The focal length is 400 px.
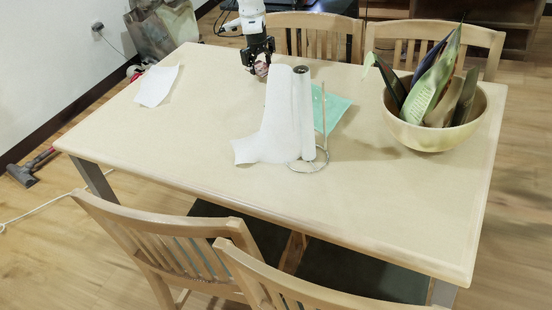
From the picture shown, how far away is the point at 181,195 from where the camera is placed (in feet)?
7.13

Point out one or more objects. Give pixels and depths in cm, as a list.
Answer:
- chair (330, 19): 158.1 cm
- dark green packet (468, 90): 93.0 cm
- snack packet (437, 76): 97.0 cm
- paper towel holder (324, 164): 109.4 cm
- white paper sheet (149, 92): 150.3 cm

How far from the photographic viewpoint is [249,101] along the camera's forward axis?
1.39 meters

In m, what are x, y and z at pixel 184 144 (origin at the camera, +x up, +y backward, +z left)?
(0.033, -1.251, 0.286)

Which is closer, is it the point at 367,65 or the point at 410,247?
the point at 410,247

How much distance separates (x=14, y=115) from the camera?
251.7cm

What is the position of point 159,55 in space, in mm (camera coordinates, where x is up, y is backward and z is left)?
(787, -3161, 919)

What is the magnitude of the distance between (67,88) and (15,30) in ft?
1.63

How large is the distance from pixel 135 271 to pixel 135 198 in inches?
18.81

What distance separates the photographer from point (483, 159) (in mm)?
1043

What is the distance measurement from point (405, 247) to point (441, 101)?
1.648 ft

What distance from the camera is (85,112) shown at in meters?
2.94

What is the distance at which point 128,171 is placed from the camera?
1213 millimetres

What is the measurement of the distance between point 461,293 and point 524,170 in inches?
32.05

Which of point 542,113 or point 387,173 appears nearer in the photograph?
point 387,173

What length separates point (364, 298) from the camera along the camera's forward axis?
27.19 inches

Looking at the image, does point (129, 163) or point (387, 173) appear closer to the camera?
point (387, 173)

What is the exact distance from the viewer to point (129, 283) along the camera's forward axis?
5.897ft
